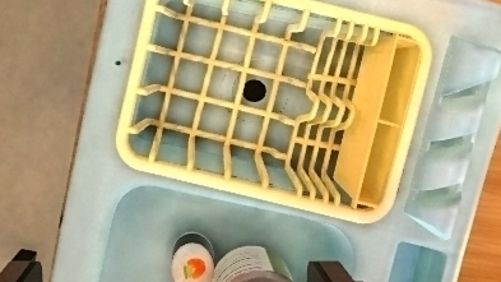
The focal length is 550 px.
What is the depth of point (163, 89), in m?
0.403
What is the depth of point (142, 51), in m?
0.346
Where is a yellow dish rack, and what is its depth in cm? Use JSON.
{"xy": [380, 120], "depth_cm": 35.0}
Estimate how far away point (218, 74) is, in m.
0.409
